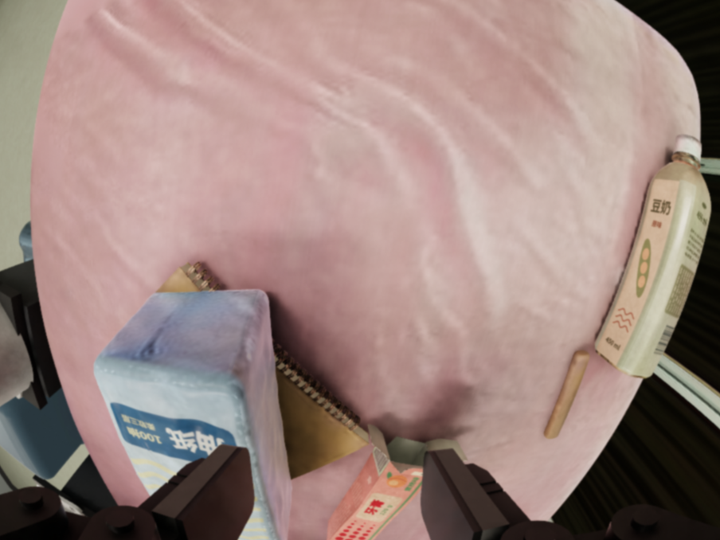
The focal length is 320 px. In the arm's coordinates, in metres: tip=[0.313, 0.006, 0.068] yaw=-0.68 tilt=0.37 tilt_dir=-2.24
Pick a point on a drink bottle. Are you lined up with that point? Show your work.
Drink bottle: at (682, 215)
Spot straight below the gripper: (345, 289)
Error right in the picture ≈ 0.266 m
Error up in the picture ≈ 0.072 m
Picture right, in the arm's axes = (cos(yaw), sin(yaw)) = (cos(-0.68), sin(-0.68)) = (0.778, -0.629)
Picture up, in the arm's axes = (-sin(yaw), cos(yaw)) = (0.629, 0.778)
Move = error right · picture right + error up · picture up = 0.266 · (0.778, -0.629) + 0.072 · (0.629, 0.778) = (0.252, -0.111) m
Goal = tip + move = (0.313, 0.006) + (0.252, -0.111) = (0.565, -0.105) m
Distance to move = √(0.252² + (-0.111)²) = 0.275 m
Lined up (within 0.02 m)? 0.275 ≥ 0.02, so no
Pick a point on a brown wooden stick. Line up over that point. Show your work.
Brown wooden stick: at (576, 373)
Spot straight below the gripper: (345, 289)
Error right in the picture ≈ 0.210 m
Error up in the picture ≈ -0.081 m
Picture right, in the arm's axes = (cos(yaw), sin(yaw)) = (cos(-0.68), sin(-0.68)) = (0.778, -0.629)
Picture up, in the arm's axes = (-sin(yaw), cos(yaw)) = (0.629, 0.778)
Move = error right · picture right + error up · picture up = 0.210 · (0.778, -0.629) + (-0.081) · (0.629, 0.778) = (0.112, -0.195) m
Goal = tip + move = (0.313, 0.006) + (0.112, -0.195) = (0.425, -0.189) m
Distance to move = √(0.112² + (-0.195)²) = 0.225 m
Lined up before the move (within 0.02 m)? 0.225 ≥ 0.02, so no
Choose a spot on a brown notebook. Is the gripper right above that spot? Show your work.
Brown notebook: at (331, 431)
Spot straight below the gripper: (345, 289)
Error right in the picture ≈ -0.013 m
Error up in the picture ≈ -0.121 m
Picture right, in the arm's axes = (cos(yaw), sin(yaw)) = (cos(-0.68), sin(-0.68)) = (0.778, -0.629)
Picture up, in the arm's axes = (-sin(yaw), cos(yaw)) = (0.629, 0.778)
Move = error right · picture right + error up · picture up = -0.013 · (0.778, -0.629) + (-0.121) · (0.629, 0.778) = (-0.086, -0.086) m
Goal = tip + move = (0.313, 0.006) + (-0.086, -0.086) = (0.227, -0.080) m
Distance to move = √((-0.086)² + (-0.086)²) = 0.122 m
Lined up (within 0.02 m)? 0.122 ≥ 0.02, so no
